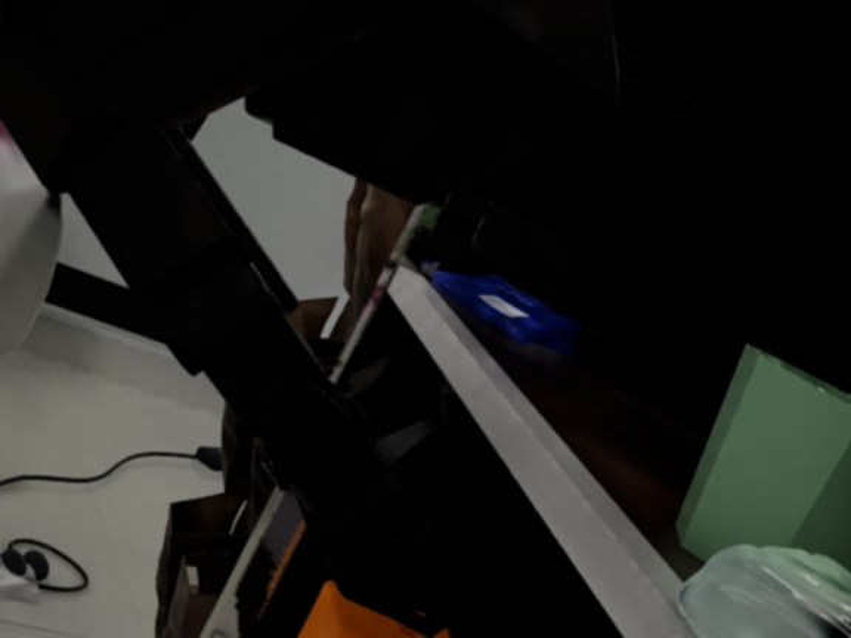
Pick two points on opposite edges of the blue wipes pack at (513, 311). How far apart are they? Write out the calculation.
Actual span ~ 10.4 cm
Opposite edges: (445, 271), (571, 345)
Span in pixels = sqrt((571 - 445)**2 + (345 - 271)**2) = 146 px
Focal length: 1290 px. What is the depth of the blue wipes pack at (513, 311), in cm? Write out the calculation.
Distance = focal length * actual span / span in pixels = 1290 * 10.4 / 146 = 91.9 cm
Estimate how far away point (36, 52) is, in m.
0.781
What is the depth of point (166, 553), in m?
1.104
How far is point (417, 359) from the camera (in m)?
0.937
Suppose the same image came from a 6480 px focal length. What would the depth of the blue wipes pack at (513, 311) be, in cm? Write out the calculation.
Distance = focal length * actual span / span in pixels = 6480 * 10.4 / 146 = 461.6 cm
